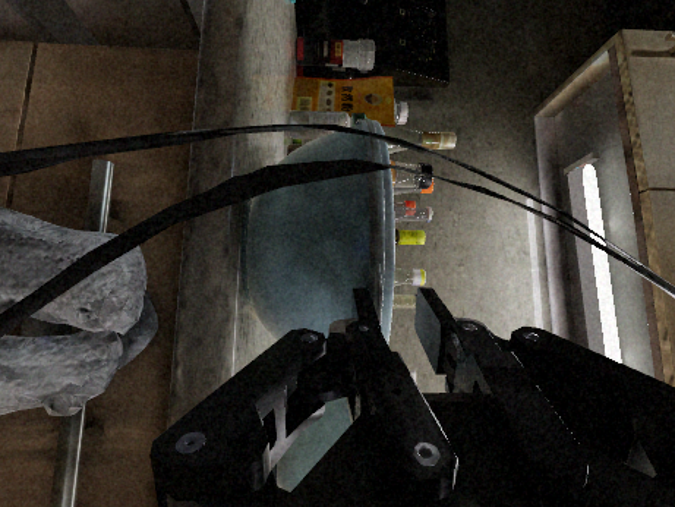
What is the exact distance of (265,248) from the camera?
0.676ft

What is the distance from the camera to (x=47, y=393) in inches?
7.62

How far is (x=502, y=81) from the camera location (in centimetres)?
92.5

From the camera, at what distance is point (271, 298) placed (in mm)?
209

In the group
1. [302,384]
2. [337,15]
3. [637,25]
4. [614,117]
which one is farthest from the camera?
[637,25]

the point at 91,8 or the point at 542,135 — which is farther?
the point at 542,135

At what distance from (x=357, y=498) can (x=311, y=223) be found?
13.9 centimetres

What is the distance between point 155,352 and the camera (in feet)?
0.800

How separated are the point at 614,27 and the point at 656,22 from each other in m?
0.110

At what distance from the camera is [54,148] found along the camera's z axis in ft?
0.231

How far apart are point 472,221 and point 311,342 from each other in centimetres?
82.2

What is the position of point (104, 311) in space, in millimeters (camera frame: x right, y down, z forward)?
(-126, 31, 200)

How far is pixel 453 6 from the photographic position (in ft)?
3.124

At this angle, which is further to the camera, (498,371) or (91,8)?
(91,8)

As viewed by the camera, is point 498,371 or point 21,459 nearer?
point 498,371

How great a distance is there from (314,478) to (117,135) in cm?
27.9

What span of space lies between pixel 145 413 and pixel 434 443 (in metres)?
0.228

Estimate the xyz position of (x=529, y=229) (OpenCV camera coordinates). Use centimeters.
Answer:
(45.7, -5.7, 86.6)

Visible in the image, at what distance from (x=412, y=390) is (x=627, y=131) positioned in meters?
0.774

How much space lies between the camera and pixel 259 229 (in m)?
0.212

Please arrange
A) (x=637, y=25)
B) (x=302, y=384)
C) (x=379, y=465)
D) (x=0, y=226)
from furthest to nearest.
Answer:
(x=637, y=25)
(x=0, y=226)
(x=302, y=384)
(x=379, y=465)

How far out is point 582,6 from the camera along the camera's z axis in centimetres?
97.2

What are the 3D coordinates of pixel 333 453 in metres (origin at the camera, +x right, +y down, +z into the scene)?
(-0.001, 0.043, 0.079)
